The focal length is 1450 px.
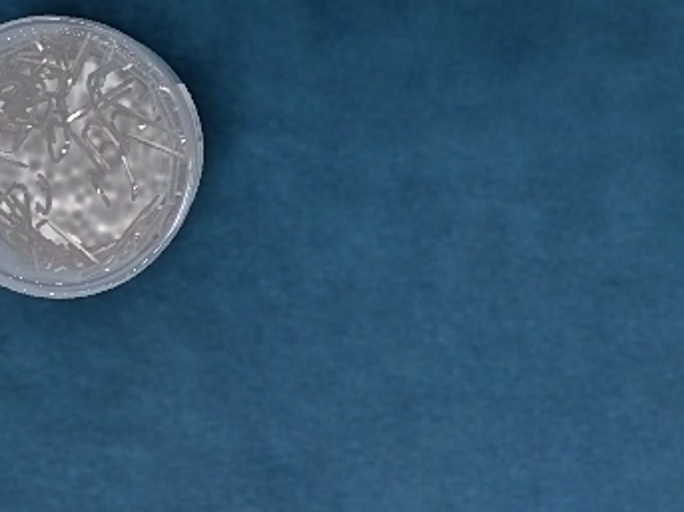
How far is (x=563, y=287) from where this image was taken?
1.107 ft

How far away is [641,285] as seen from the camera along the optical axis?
337 mm

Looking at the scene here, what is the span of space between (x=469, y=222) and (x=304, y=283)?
41 mm

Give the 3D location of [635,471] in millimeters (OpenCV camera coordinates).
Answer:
(69, 51, 343)

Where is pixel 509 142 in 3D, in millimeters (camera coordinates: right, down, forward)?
(38, -25, 333)

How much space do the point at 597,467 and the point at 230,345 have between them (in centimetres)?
9.1

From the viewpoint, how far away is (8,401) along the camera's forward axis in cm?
34.1

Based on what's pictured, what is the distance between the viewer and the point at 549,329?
0.339m

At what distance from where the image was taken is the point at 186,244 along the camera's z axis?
1.102 feet

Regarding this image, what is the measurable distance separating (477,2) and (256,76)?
5.2cm

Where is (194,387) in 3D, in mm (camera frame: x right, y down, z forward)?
(-35, 31, 341)

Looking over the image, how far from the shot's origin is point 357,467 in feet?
1.126

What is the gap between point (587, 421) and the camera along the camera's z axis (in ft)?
1.121

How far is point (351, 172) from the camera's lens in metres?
0.334

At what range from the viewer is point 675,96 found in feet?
1.088

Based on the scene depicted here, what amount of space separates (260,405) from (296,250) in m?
0.038
